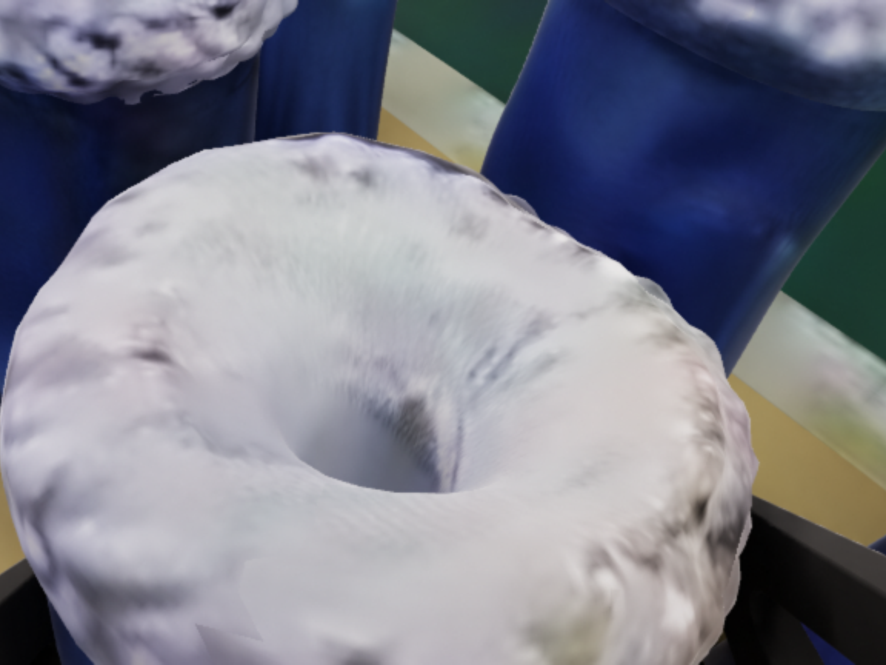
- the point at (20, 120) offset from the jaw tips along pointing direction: 6 centimetres
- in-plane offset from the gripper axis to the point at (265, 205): left 2 centimetres / up 5 centimetres
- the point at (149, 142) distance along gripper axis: 7 centimetres
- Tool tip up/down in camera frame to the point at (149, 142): up
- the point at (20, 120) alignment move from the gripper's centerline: left 7 centimetres / up 5 centimetres
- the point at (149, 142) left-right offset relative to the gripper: left 5 centimetres
